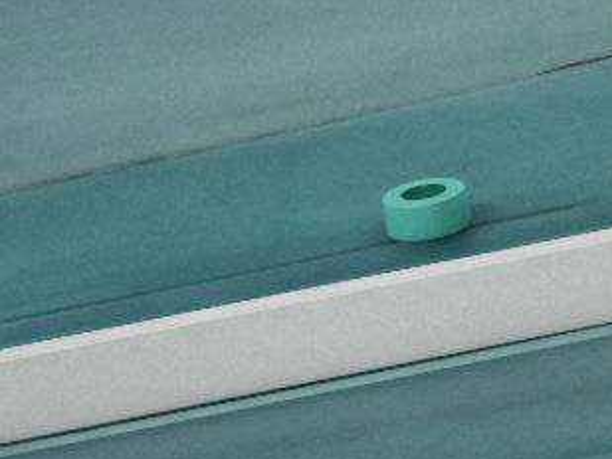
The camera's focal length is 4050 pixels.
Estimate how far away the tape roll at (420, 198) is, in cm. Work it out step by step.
True span ≈ 4.2 cm
Edges: (386, 217), (467, 202)
Span in the image = √((467 - 386)² + (217 - 202)²) = 82 px
Distance from the camera = focal length · true span / span in the image = 4050 · 4.2 / 82 = 207.4 cm
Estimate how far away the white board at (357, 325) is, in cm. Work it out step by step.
True span ≈ 4.3 cm
Edges: (349, 281), (367, 371)
Span in the image = √((367 - 349)² + (371 - 281)²) = 92 px
Distance from the camera = focal length · true span / span in the image = 4050 · 4.3 / 92 = 189.3 cm
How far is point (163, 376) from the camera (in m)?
1.872
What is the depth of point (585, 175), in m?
2.113
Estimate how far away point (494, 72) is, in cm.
229.4
